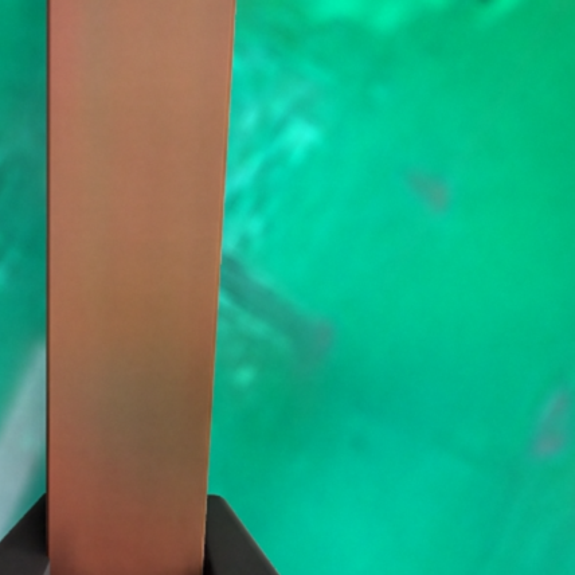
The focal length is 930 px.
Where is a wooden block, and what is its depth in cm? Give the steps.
Pixel: (130, 121)
Opposite edges: (46, 322), (217, 322)
Size in pixels = 217 - 46 = 171 px
Actual size ≈ 1.5 cm
Distance = focal length × actual size / size in pixels = 930 × 1.5 / 171 = 8.2 cm
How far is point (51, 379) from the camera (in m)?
0.08
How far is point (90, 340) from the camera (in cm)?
8.3
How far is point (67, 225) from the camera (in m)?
0.08
